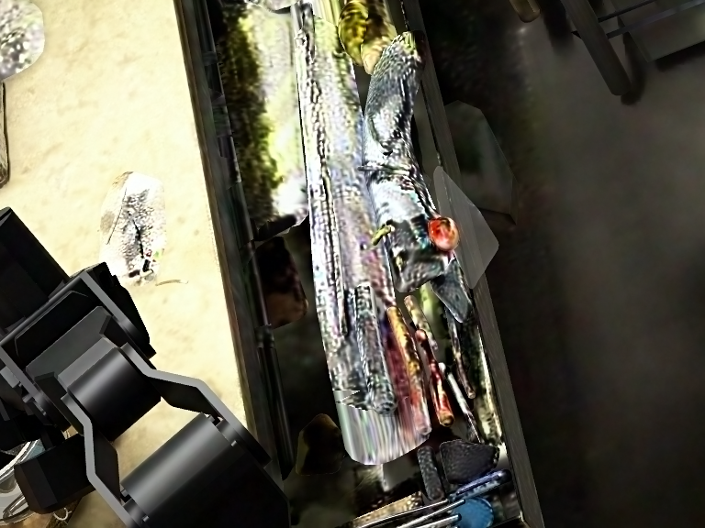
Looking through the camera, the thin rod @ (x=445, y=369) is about 7.9 feet away.
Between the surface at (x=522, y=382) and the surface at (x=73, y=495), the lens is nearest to the surface at (x=73, y=495).
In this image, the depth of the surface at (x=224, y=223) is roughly 7.8 feet.
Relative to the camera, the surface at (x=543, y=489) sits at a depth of 10.5 feet.
